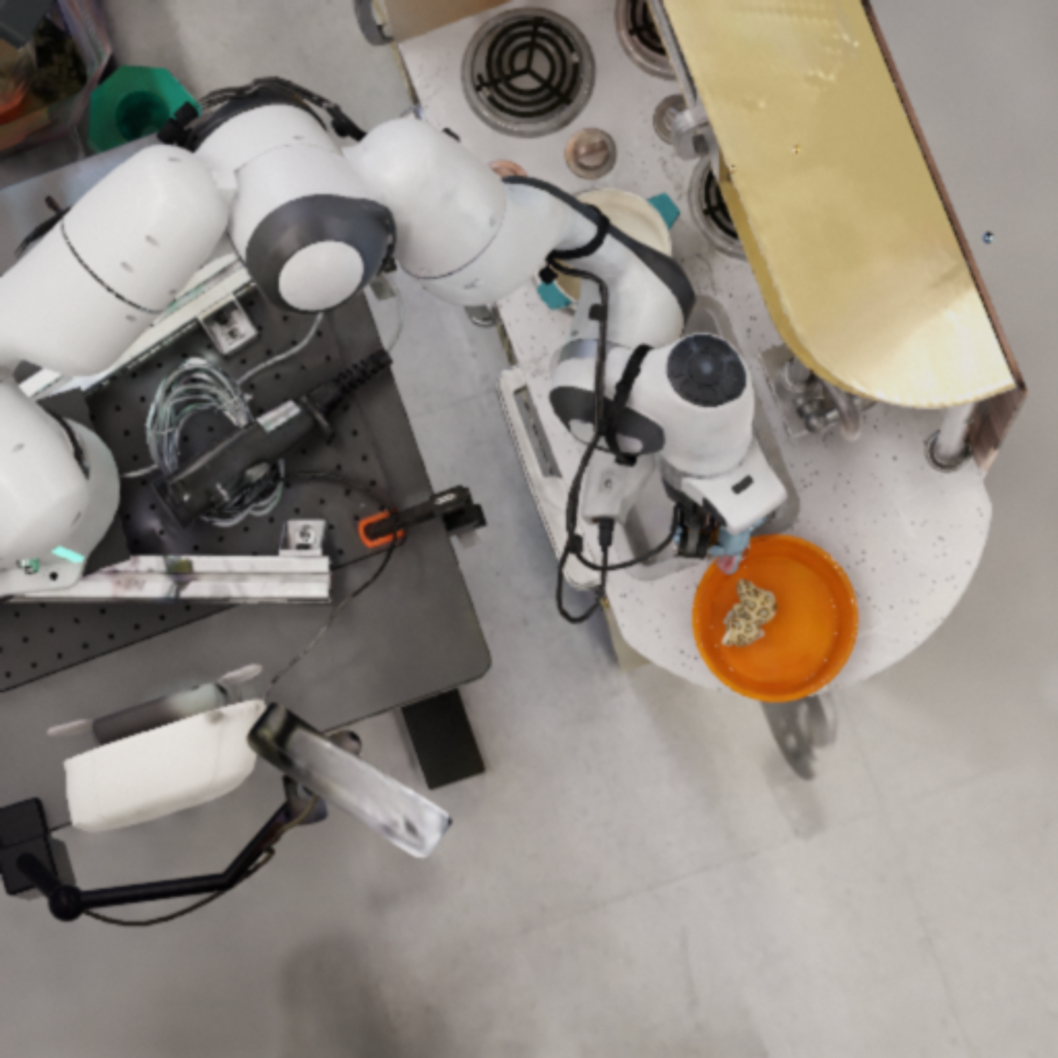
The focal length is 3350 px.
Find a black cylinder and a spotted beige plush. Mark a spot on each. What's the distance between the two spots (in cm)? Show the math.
Black cylinder: pixel (226, 470), depth: about 307.4 cm
Spotted beige plush: pixel (742, 618), depth: about 325.4 cm
Gap in the image plane: about 50.6 cm
Depth gap = 325.4 - 307.4 = 18.0 cm
Distance = sqrt(gap in the image plane^2 + depth gap^2) = sqrt(50.6^2 + 18.0^2) = 53.7 cm
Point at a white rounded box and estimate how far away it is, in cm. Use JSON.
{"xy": [201, 736], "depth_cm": 294.4}
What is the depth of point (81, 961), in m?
3.834
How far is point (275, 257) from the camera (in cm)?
262.3
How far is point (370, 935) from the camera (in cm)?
382.2
